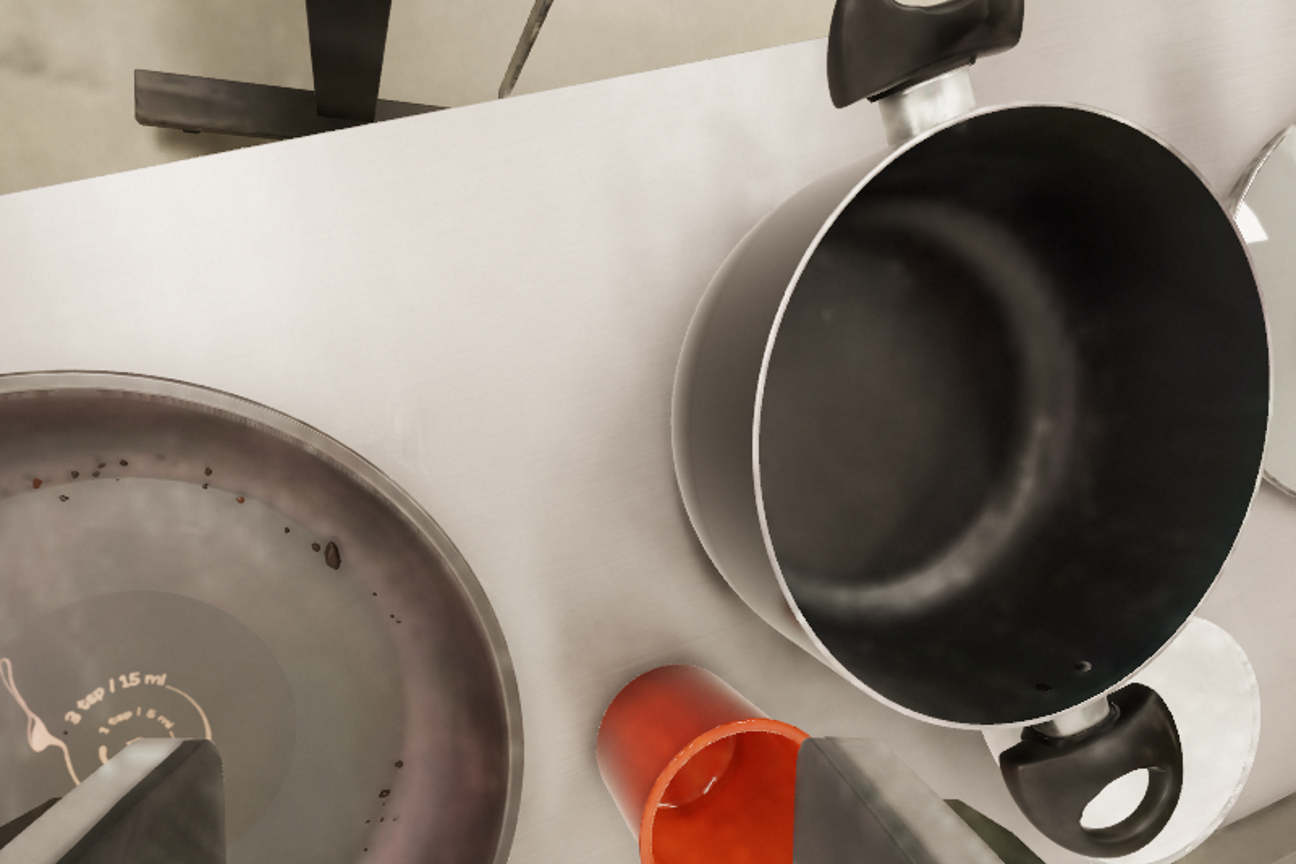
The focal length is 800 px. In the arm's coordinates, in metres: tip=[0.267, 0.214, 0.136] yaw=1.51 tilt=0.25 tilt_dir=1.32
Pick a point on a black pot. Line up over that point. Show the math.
Black pot: pixel (963, 372)
Going straight down, the gripper lands at: (388, 478)
Error right in the image ≈ 0.301 m
Error up in the image ≈ 0.035 m
Image right, in the arm's axes = (cos(yaw), sin(yaw)) = (cos(1.51), sin(1.51)) = (0.061, 0.998)
Image up, in the arm's axes = (-sin(yaw), cos(yaw)) = (-0.998, 0.061)
Move = error right · image right + error up · image up = 0.301 · (0.061, 0.998) + 0.035 · (-0.998, 0.061) = (-0.017, 0.303) m
New position = tip + move = (0.267, 0.214) + (-0.017, 0.303) = (0.250, 0.517) m
Distance to move = √((-0.017)² + 0.303²) = 0.303 m
Lined up to begin with (within 0.02 m)? 0.303 ≥ 0.02, so no
